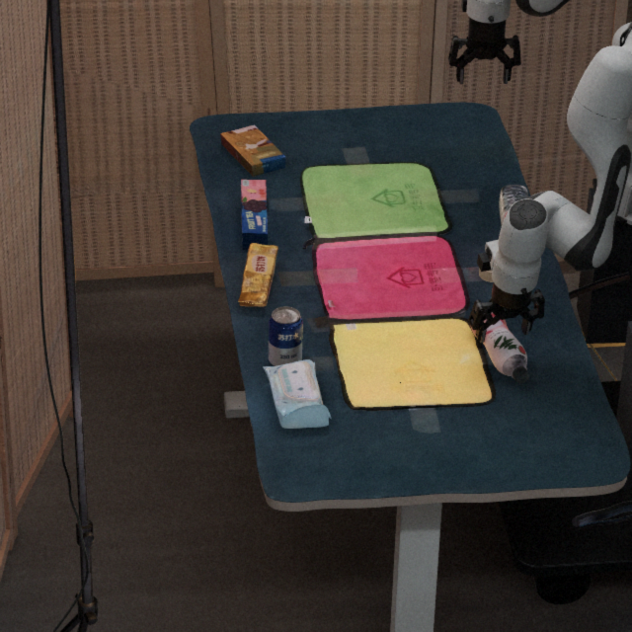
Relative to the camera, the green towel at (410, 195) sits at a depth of 5.10 meters.
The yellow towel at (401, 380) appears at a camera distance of 4.55 meters.
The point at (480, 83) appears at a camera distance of 5.74 meters.
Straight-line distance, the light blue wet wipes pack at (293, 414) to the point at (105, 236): 1.64 meters.
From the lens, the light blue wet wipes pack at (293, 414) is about 4.40 meters away.
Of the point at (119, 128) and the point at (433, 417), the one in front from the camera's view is the point at (433, 417).
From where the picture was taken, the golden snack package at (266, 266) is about 4.79 meters away.
